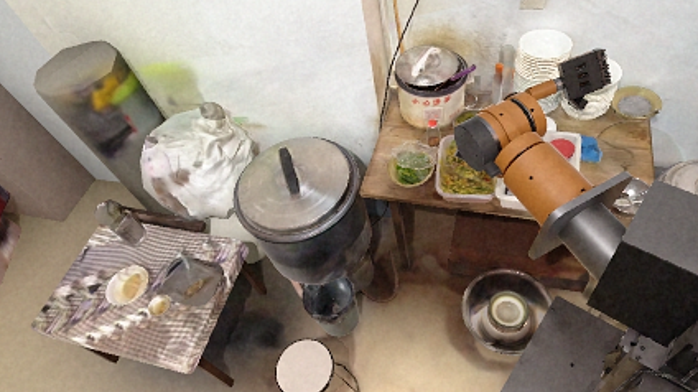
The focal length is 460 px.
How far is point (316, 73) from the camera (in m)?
1.813
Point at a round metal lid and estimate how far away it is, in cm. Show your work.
Location: (279, 173)
Edge pixels: (243, 210), (345, 159)
Apparent size = sqrt((345 - 243)^2 + (210 - 159)^2) = 114 px
Real size ≈ 44.2 cm
Depth = focal length * real size / apparent size = 460 * 44.2 / 114 = 178.4 cm
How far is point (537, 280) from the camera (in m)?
2.071
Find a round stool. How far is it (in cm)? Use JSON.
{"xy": [305, 363], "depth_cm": 170.6}
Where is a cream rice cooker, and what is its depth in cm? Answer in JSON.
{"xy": [428, 104], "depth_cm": 173.7}
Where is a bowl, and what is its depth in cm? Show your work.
Location: (516, 300)
Edge pixels: (488, 308), (528, 308)
Apparent size = 528 - 488 = 40 px
Real size ≈ 16.6 cm
Depth = focal length * real size / apparent size = 460 * 16.6 / 40 = 190.9 cm
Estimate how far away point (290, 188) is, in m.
1.714
